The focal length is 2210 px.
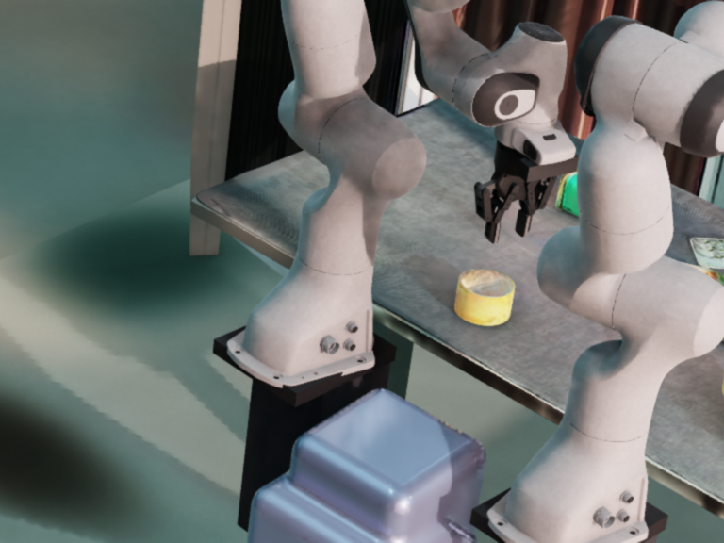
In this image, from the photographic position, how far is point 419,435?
3003mm

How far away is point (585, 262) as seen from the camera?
2.676 meters

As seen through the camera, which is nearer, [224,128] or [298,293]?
[298,293]

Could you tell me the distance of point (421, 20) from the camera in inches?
122.29

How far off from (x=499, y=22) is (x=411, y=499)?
147.1 centimetres

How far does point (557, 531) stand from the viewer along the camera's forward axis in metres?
2.812

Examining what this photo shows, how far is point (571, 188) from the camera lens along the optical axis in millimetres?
3627

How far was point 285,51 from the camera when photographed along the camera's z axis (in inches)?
176.22

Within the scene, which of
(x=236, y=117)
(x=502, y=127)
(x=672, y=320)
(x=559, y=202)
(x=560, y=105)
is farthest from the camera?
(x=236, y=117)

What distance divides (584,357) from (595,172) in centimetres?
37.0

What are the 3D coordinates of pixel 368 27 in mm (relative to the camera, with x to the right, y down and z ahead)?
(8, -320, 2908)

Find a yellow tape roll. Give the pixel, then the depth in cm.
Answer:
(490, 301), 329.9 cm

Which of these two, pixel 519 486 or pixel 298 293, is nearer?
pixel 519 486

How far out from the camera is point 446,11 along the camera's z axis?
2986 millimetres

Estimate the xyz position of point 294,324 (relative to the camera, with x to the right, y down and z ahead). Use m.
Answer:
(-0.094, 0.074, 3.093)

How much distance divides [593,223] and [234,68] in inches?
84.05

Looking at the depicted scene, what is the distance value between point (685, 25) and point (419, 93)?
1681 mm

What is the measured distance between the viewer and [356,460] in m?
2.936
